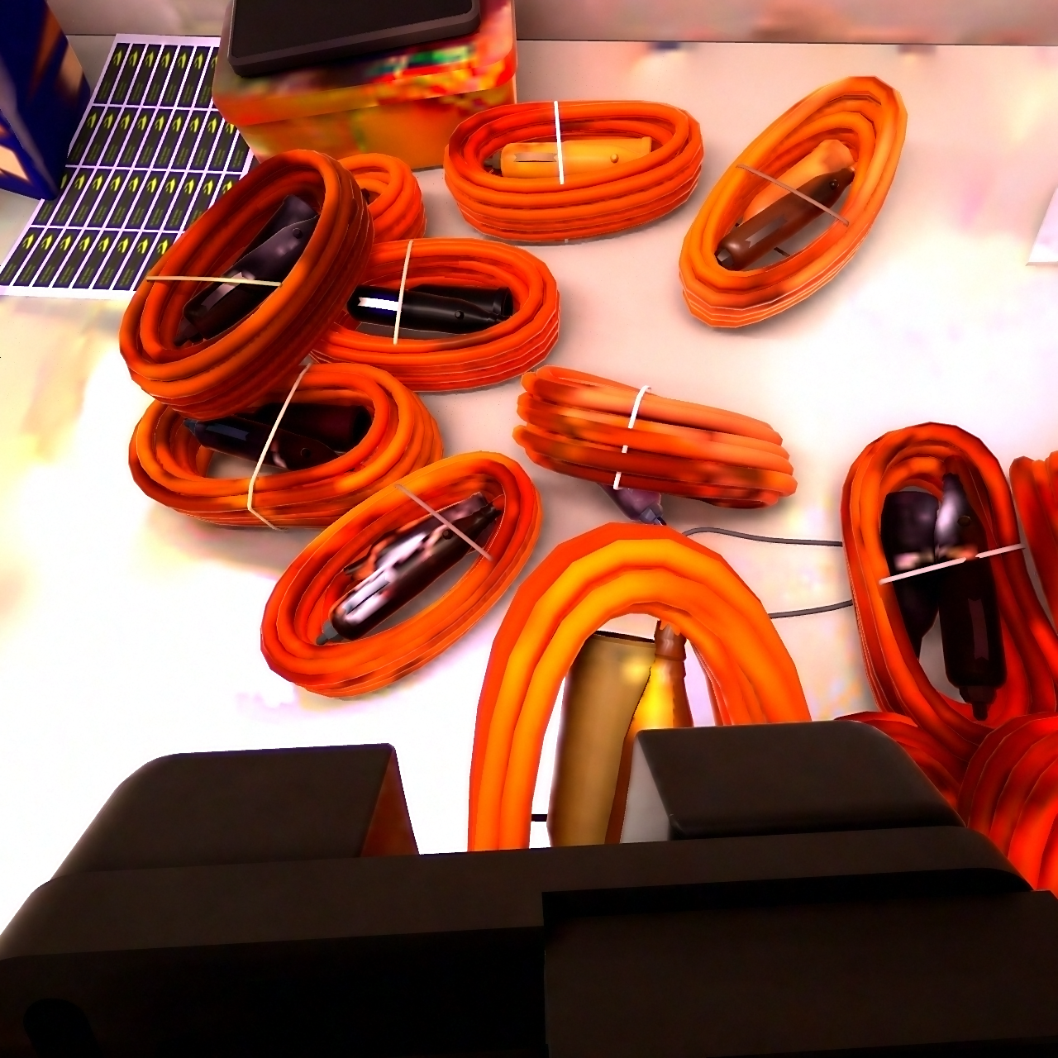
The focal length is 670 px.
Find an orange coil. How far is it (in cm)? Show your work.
Pixel: (533, 664)
Edges: (470, 768), (752, 590)
Apparent size = √((752 - 470)² + (768 - 590)²) = 333 px
True size ≈ 7.9 cm
Depth = focal length · true size / apparent size = 670 · 7.9 / 333 = 15.9 cm
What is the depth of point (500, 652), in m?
0.162
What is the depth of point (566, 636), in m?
0.150
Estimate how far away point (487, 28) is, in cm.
37.7
